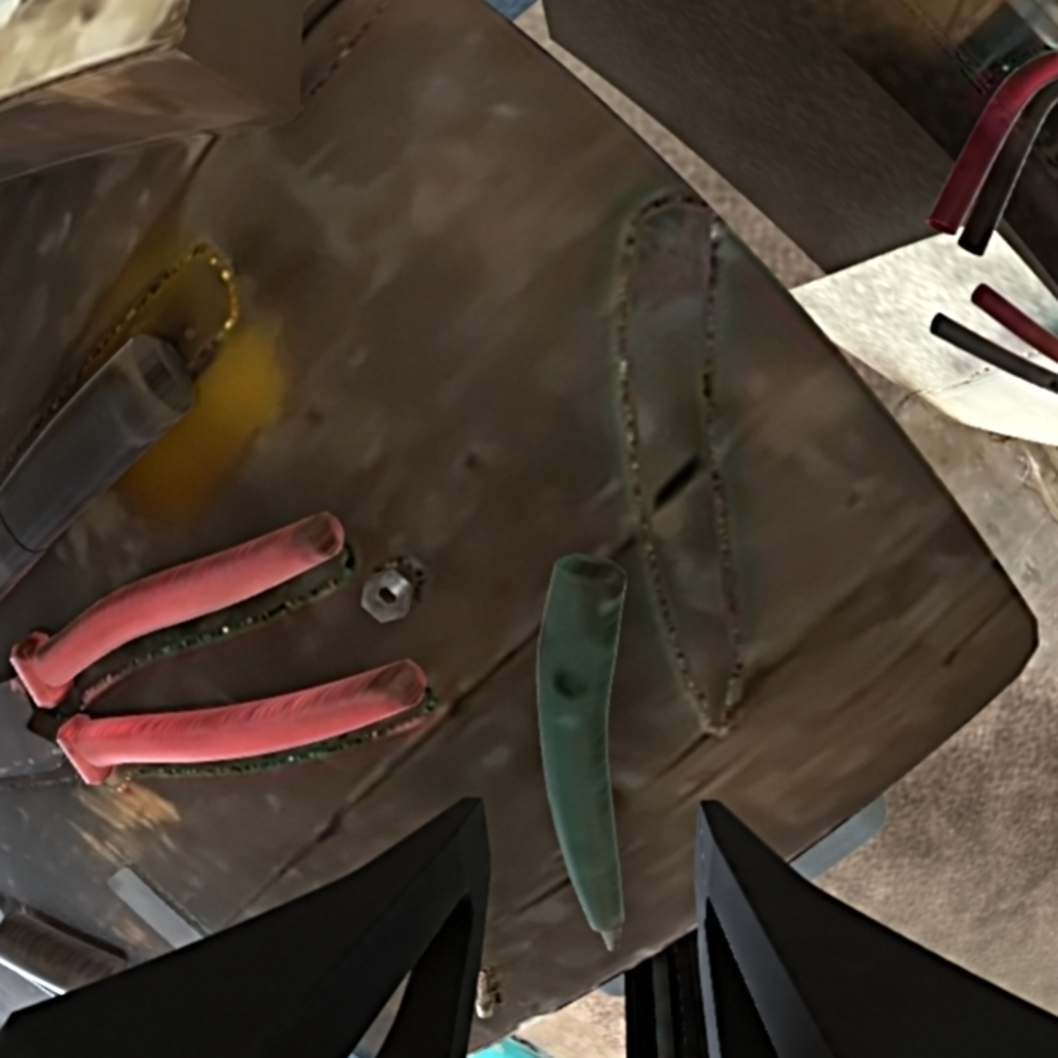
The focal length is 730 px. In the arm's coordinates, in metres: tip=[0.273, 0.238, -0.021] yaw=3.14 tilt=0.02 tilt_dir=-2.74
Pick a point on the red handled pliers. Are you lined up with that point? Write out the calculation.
Red handled pliers: pixel (5, 743)
Spot straight below the gripper: (597, 668)
Offset right in the image ≈ -0.185 m
Offset up in the image ≈ -0.033 m
Image right, in the arm's axes = (cos(yaw), sin(yaw)) = (cos(3.14), sin(3.14)) = (-1.000, 0.002)
Image up, in the arm's axes = (-sin(yaw), cos(yaw)) = (-0.002, -1.000)
Move = offset right × image right + offset up × image up = -0.185 × (-1.000, 0.002) + (-0.033) × (-0.002, -1.000) = (0.185, 0.033) m
New position = tip + move = (0.273, 0.238) + (0.185, 0.033) = (0.458, 0.271) m
Length of the move = √(0.185² + 0.033²) = 0.188 m
Lined up (within 0.02 m)? 0.188 ≥ 0.02, so no
